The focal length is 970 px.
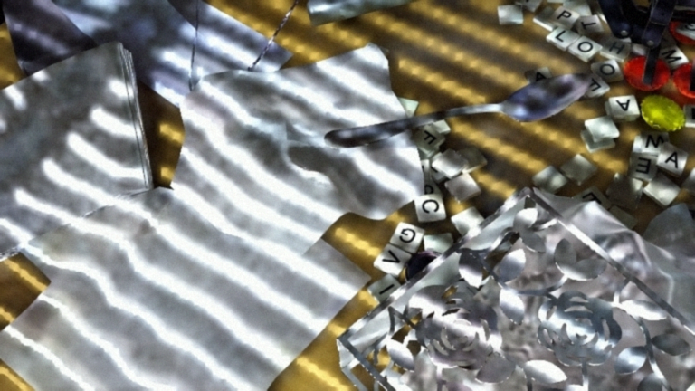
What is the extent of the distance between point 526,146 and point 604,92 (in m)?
0.073

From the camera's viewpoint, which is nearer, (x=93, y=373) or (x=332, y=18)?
(x=93, y=373)

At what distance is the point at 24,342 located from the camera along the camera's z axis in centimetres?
61.7

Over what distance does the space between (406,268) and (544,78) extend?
0.637 feet

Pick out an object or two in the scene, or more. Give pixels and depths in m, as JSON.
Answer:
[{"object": "silver box", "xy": [425, 290], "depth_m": 0.562}, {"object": "yellow bottle cap", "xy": [661, 120], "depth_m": 0.676}, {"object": "metal spoon", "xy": [519, 109], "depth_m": 0.699}, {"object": "white crumpled cloth", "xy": [261, 163], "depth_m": 0.659}]

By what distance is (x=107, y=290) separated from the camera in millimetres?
634

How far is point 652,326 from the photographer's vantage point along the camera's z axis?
55.7 centimetres

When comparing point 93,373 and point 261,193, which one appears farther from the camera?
point 261,193

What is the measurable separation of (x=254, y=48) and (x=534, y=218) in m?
0.286

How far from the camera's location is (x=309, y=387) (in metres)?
0.583

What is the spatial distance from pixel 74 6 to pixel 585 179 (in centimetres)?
42.1

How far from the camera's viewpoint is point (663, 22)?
0.630m

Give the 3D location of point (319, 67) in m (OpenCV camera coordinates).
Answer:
(-0.021, -0.097, 0.738)

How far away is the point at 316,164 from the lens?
2.183 ft

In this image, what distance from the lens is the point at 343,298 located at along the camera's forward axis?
24.15 inches

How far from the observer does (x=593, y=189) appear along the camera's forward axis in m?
0.647

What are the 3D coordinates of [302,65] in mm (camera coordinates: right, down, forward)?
(-34, -99, 740)

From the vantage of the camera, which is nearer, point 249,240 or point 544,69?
point 249,240
